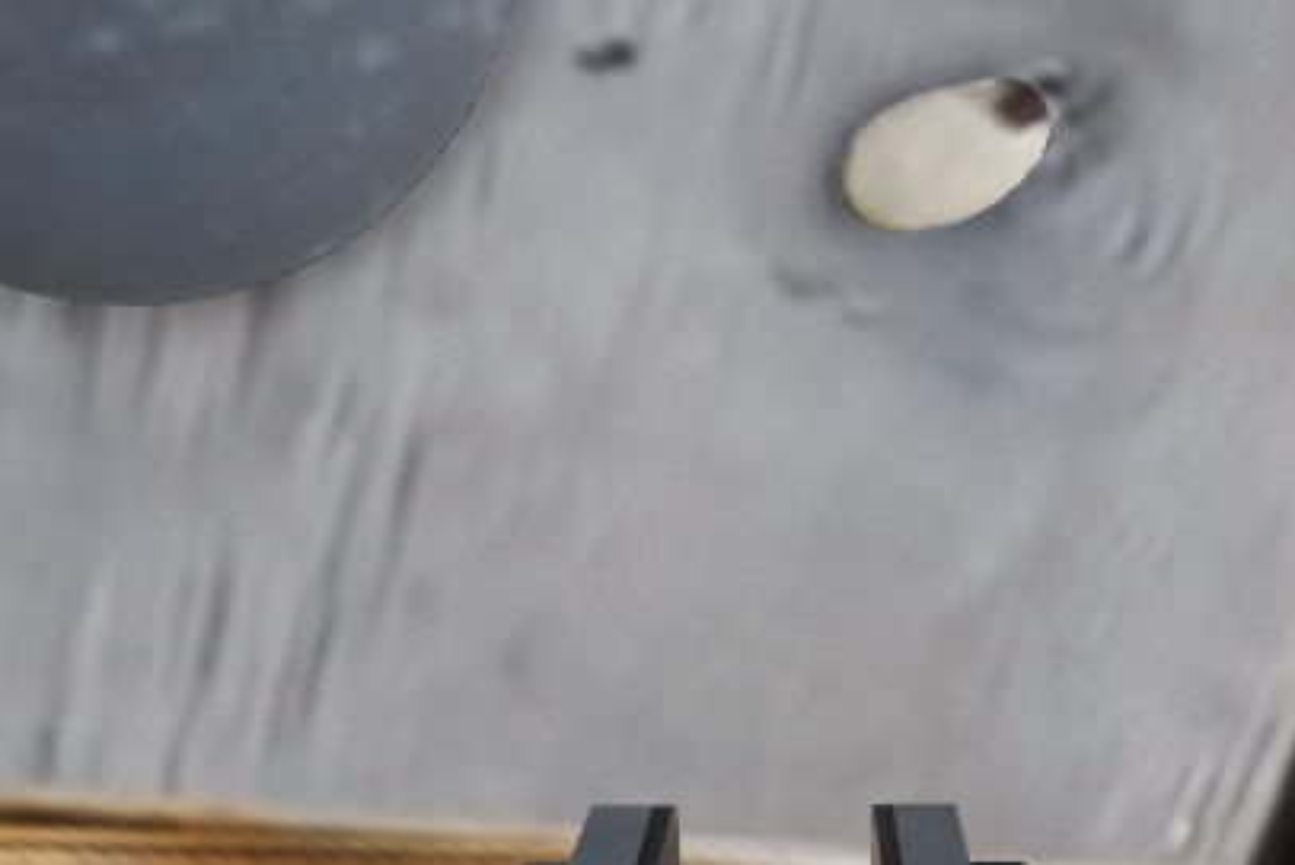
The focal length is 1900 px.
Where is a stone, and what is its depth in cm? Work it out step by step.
Location: (1003, 138)
Edge pixels: (840, 194), (1048, 116)
Apparent size = √((1048 - 840)² + (194 - 116)²) = 222 px
Real size ≈ 2.5 cm
Distance from the camera = focal length · real size / apparent size = 1900 · 2.5 / 222 = 21.4 cm
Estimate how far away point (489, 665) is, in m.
0.244
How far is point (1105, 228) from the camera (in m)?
0.228
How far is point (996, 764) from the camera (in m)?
0.248
